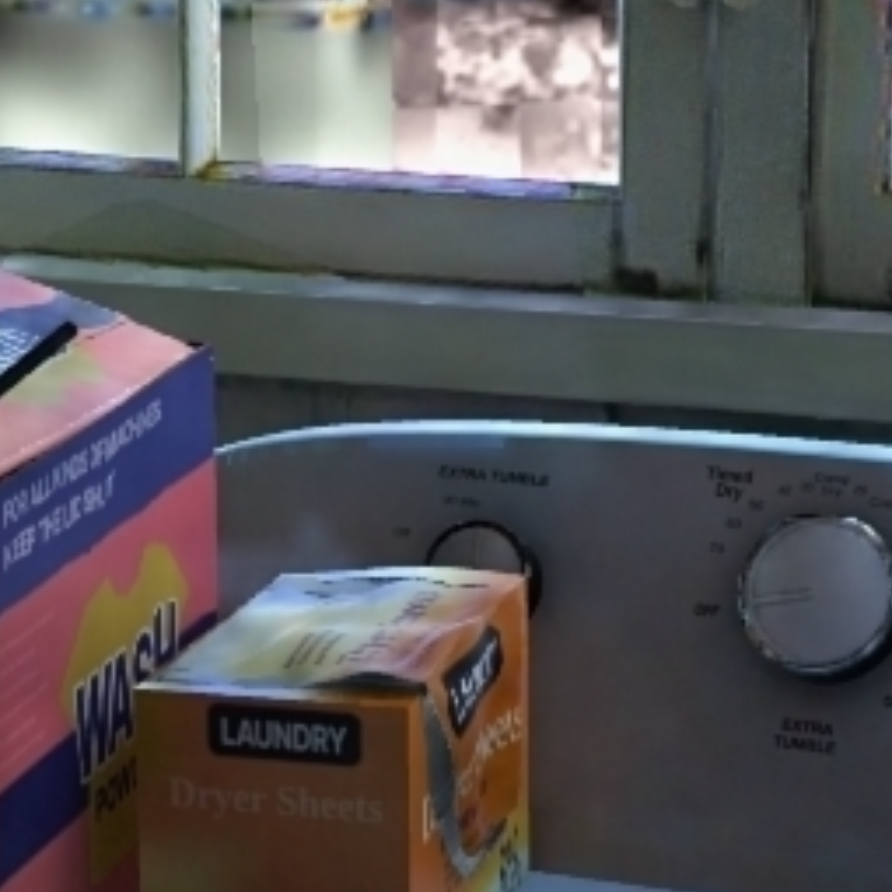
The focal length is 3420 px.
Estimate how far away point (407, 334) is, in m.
1.74
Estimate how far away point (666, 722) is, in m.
1.41
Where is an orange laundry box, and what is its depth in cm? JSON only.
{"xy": [239, 795], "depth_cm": 124.7}
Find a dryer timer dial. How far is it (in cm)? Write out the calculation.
Location: (799, 596)
Edges: (762, 537), (884, 659)
Apparent size = sqrt((884 - 762)^2 + (659 - 537)^2) = 173 px
Physical size: about 7.0 cm
Distance from the camera = focal length * physical size / apparent size = 3420 * 7.0 / 173 = 138.4 cm
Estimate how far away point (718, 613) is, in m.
1.42
